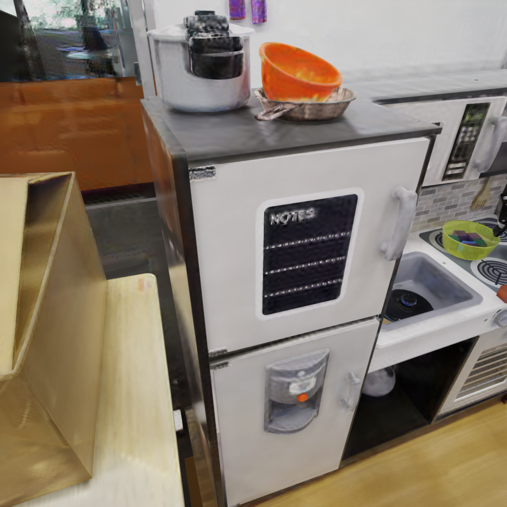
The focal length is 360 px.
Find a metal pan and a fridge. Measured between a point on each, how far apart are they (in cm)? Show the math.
Metal pan: at (308, 115), depth ≈ 42.1 cm
Fridge: at (298, 414), depth ≈ 65.2 cm
Gap in the image plane ≈ 45.5 cm
Depth gap = 65.2 − 42.1 = 23.1 cm
Distance = √(gap in the image plane² + depth gap²) = √(45.5² + 23.1²) = 51.0 cm
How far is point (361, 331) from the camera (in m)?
0.580
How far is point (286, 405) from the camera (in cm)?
64.8
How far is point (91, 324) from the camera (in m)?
0.765
